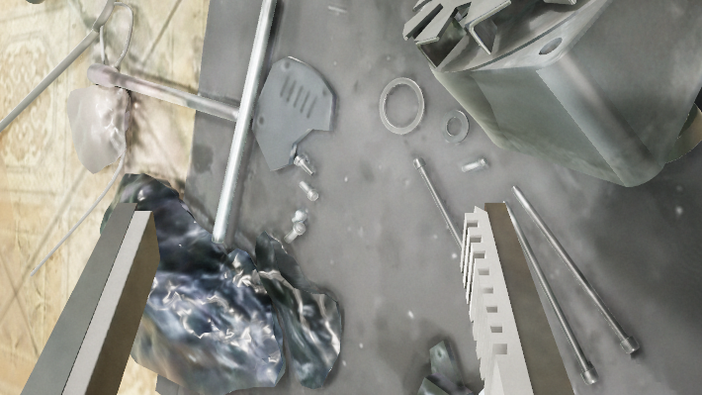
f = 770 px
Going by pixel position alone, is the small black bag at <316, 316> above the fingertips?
No
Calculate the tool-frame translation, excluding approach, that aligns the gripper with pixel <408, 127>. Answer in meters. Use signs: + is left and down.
-0.045, 0.164
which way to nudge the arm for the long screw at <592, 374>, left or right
right
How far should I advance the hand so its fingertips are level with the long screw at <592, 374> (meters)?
0.167
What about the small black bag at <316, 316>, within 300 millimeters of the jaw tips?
No
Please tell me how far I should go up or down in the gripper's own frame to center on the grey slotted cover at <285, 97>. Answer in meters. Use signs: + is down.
0.182
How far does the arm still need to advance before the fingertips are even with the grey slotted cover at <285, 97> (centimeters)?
38.3
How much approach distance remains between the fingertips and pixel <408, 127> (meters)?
0.309
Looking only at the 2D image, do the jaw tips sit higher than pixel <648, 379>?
Yes
